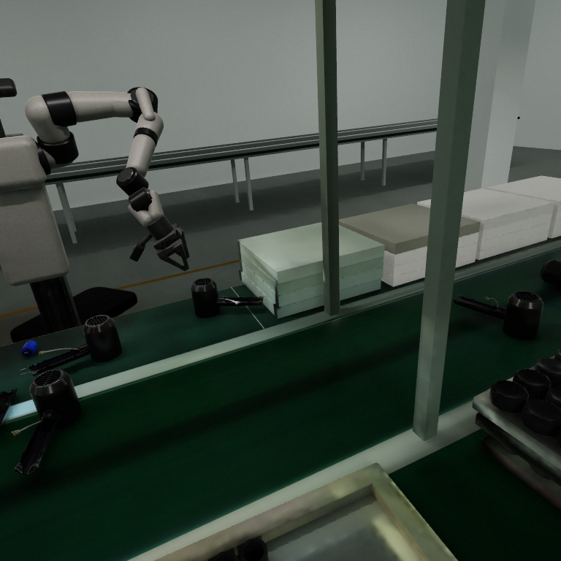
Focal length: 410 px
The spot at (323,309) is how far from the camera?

118.5 cm

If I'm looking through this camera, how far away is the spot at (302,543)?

56.8 cm

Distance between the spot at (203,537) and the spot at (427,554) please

30.6 cm

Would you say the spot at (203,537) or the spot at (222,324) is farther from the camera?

The spot at (222,324)

